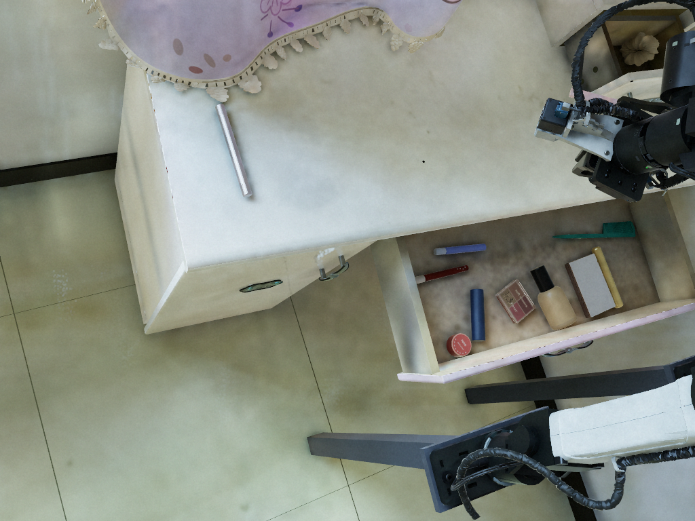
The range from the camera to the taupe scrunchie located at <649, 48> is 41.9 in.
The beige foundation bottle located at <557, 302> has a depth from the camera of 41.6 in.
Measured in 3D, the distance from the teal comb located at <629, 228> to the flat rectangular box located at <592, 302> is 7.8 in.
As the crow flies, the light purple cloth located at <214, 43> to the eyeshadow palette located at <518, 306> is 25.2 in.
